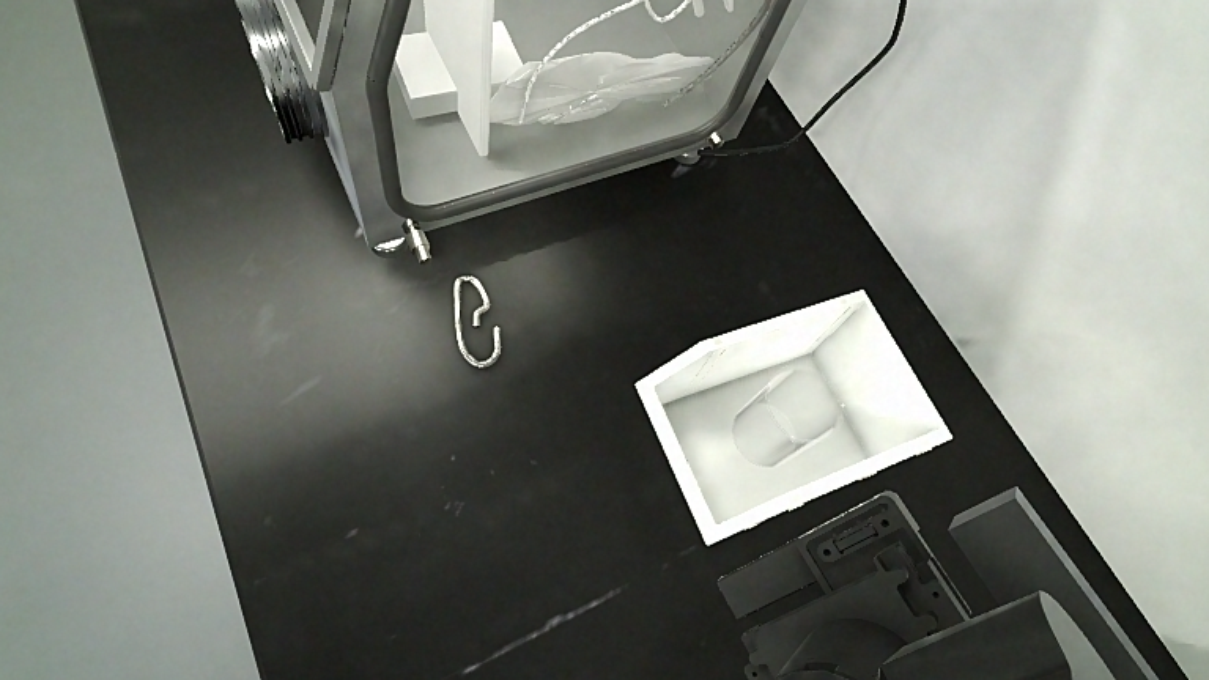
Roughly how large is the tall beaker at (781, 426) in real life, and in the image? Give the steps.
True size ≈ 11.1 cm
Edge pixels: (747, 460), (829, 379)
Size in the image = √((829 - 747)² + (460 - 379)²) = 115 px
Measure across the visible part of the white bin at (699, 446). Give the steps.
True size ≈ 23.2 cm
Edge pixels: (669, 459), (903, 357)
Size in the image = √((903 - 669)² + (459 - 357)²) = 255 px
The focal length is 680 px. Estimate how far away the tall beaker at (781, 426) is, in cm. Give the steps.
Distance from the camera = focal length · true size / size in the image = 680 · 11.1 / 115 = 65.6 cm
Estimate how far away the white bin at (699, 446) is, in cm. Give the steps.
Distance from the camera = focal length · true size / size in the image = 680 · 23.2 / 255 = 61.9 cm
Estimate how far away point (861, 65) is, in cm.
75.0
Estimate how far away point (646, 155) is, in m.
0.719
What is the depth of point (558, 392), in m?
0.653
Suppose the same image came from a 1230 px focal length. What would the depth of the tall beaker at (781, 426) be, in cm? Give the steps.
Distance from the camera = focal length · true size / size in the image = 1230 · 11.1 / 115 = 118.7 cm
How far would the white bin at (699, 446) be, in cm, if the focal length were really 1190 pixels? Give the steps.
Distance from the camera = focal length · true size / size in the image = 1190 · 23.2 / 255 = 108.3 cm
